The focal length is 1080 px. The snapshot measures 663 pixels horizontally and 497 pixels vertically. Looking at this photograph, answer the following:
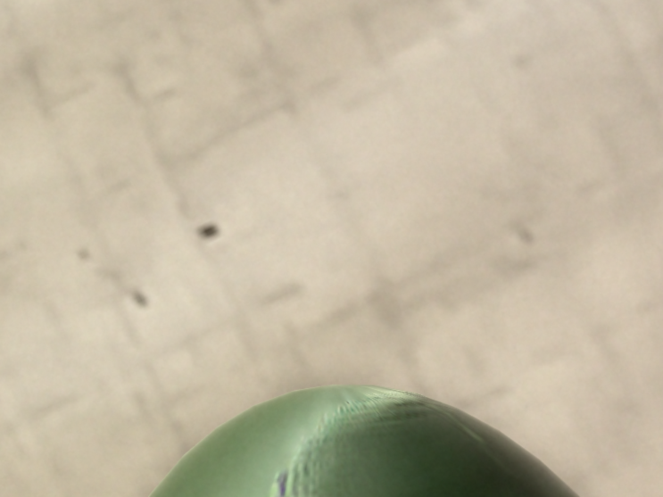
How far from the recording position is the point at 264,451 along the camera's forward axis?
3.66 inches

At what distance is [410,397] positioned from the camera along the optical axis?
102mm

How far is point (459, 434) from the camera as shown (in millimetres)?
97

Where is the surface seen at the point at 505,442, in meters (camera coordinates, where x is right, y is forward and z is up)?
(0.016, 0.102, -0.018)

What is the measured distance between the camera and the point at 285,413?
98mm

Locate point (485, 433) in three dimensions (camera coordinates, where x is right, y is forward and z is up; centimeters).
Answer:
(1.4, 10.1, -1.7)

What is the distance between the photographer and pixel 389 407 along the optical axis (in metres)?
0.098

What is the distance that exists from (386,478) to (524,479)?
14 mm

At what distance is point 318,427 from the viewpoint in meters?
0.094

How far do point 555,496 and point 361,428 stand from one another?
0.019 metres

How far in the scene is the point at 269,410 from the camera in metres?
0.099

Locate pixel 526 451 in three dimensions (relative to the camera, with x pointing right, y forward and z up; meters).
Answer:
(0.019, 0.104, -0.020)

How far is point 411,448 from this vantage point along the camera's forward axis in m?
0.093

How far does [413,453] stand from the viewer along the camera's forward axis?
0.092 meters
